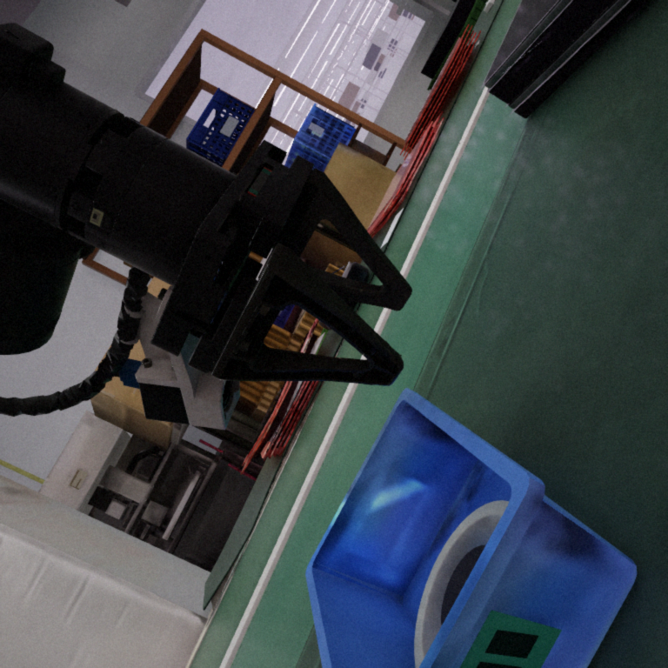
Q: Is the black rectangular slab at x=511, y=50 nearer to the camera than the spot at pixel x=663, y=57, or the other way round? Use a full sentence.
A: Of the black rectangular slab at x=511, y=50 and the spot at pixel x=663, y=57, the one nearer the lens is the spot at pixel x=663, y=57.
Q: Is the spot at pixel x=357, y=265 less than 2.3 meters from the camera?
A: Yes
Q: Is it the case that the spot at pixel x=620, y=332 is closer to the camera than the spot at pixel x=400, y=177?
A: Yes
